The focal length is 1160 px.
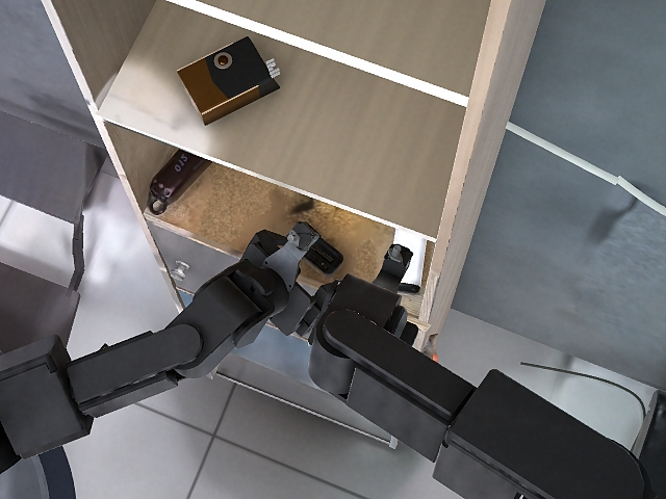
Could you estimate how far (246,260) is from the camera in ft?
4.337

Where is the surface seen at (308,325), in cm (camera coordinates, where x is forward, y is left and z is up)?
(136.0, 2.9, -9.0)

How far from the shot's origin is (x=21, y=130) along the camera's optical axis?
2.186 metres

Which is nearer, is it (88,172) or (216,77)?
(216,77)

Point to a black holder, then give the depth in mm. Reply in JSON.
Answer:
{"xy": [338, 265], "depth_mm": 1428}

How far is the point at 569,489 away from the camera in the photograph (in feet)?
3.158

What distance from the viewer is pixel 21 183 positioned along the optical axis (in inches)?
85.79

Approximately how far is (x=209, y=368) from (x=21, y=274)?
1.051m

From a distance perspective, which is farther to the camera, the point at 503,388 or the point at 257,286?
the point at 257,286

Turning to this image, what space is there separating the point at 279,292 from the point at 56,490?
110.7cm

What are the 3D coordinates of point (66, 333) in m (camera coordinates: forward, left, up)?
(2.199, 0.508, -0.159)

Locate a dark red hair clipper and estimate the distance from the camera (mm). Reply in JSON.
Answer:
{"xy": [172, 181], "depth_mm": 1449}

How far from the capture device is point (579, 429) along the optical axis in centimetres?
99.3

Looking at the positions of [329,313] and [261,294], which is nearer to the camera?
[329,313]

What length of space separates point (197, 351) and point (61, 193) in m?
1.023

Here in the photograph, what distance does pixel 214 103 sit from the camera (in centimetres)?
116.8

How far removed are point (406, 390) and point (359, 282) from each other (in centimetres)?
13.5

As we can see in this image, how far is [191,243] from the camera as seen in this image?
4.905 feet

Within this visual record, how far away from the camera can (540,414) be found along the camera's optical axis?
1000 millimetres
